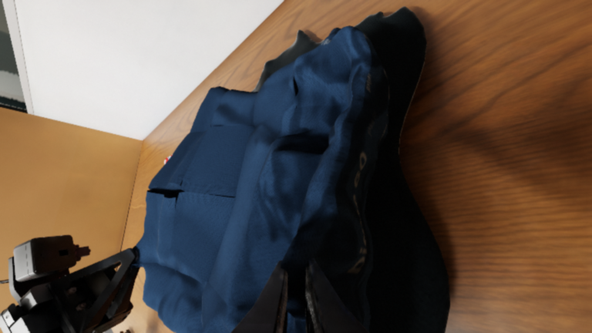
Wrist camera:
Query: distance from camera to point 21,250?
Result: 24.0 centimeters
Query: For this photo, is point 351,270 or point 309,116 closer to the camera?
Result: point 351,270
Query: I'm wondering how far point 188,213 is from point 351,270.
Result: 17.6 centimeters
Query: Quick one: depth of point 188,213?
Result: 22.0 centimeters
